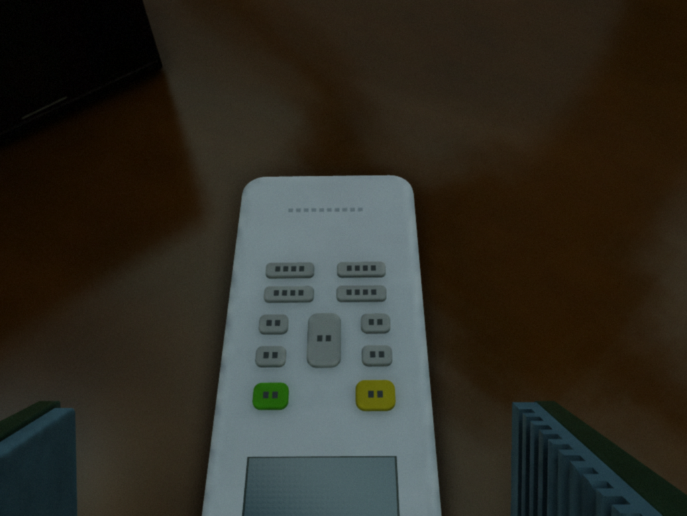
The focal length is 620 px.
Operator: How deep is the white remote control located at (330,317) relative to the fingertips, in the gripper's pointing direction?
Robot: 6.7 centimetres
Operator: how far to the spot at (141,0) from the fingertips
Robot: 19.7 centimetres
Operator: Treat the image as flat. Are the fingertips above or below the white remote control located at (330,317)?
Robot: below
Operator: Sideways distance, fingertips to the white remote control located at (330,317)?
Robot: 0.4 centimetres to the right
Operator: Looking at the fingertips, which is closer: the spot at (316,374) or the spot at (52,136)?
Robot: the spot at (316,374)
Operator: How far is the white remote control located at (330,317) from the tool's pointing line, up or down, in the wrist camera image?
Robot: 1.6 centimetres up
